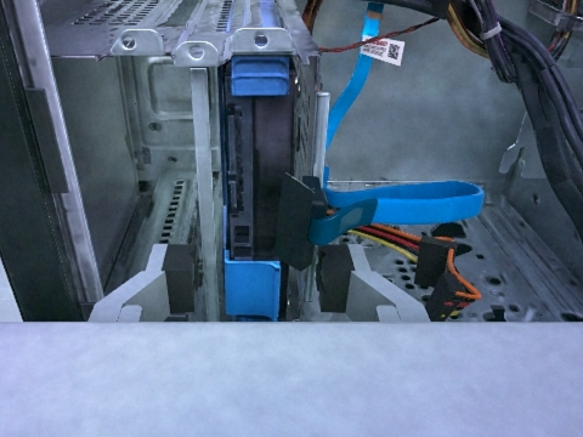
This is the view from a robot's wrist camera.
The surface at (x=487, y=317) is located 13 cm from the end effector's fingertips.
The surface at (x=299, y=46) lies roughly 7 cm from the fingertips.
